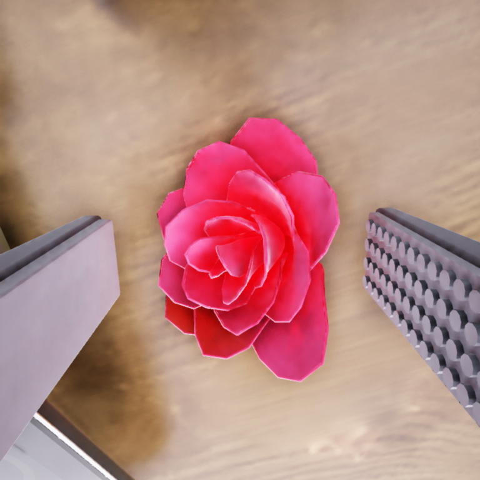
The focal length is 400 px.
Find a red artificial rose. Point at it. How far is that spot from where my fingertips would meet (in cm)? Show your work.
Where the fingertips would meet: at (239, 246), depth ≈ 10.8 cm
Red artificial rose: at (249, 252), depth ≈ 9.3 cm
Forward = object depth − fingertip depth = 9.3 − 10.8 = -1.5 cm
Right of the fingertips ≈ 0.2 cm
Down from the fingertips ≈ 0.1 cm
Straight-line distance = √(forward² + right² + down²) = √((-1.5)² + 0.2² + 0.1²) = 1.5 cm
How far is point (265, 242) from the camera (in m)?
0.081
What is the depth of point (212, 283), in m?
0.096
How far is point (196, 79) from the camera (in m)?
0.107
